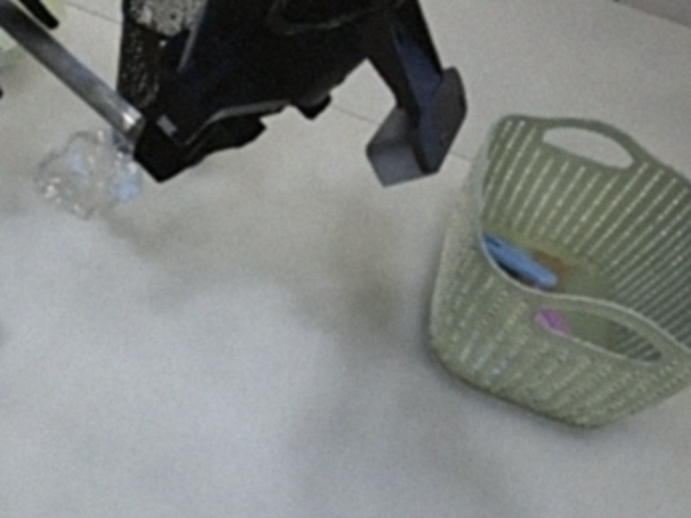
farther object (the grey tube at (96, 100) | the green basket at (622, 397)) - the green basket
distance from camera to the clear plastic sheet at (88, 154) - 47.5 cm
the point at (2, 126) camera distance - 50.0 cm
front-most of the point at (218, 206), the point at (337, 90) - the point at (218, 206)
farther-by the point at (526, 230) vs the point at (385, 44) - 32.0 cm
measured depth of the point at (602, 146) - 78.2 cm
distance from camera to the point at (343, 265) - 50.8 cm
